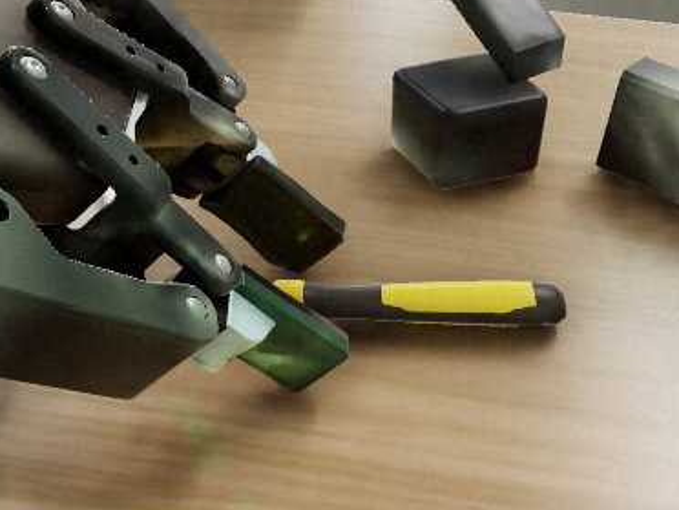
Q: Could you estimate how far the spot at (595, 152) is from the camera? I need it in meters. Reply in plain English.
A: The distance between the camera and the spot at (595, 152) comes out to 0.317 m.
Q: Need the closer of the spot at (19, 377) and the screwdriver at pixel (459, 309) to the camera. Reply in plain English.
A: Between the screwdriver at pixel (459, 309) and the spot at (19, 377), the nearer to the camera turns out to be the spot at (19, 377).
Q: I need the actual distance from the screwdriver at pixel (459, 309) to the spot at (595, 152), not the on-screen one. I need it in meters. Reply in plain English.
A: The vector from the screwdriver at pixel (459, 309) to the spot at (595, 152) has a length of 0.115 m.
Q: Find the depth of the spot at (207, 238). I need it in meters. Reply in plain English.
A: The distance between the lens and the spot at (207, 238) is 0.196 m.
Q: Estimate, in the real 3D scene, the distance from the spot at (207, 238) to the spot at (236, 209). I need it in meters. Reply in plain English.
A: The spot at (236, 209) lies at a distance from the spot at (207, 238) of about 0.052 m.
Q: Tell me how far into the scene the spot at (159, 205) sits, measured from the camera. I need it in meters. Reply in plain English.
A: The range from the camera to the spot at (159, 205) is 0.187 m.
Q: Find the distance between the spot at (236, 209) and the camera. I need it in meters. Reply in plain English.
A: The spot at (236, 209) sits 0.247 m from the camera.
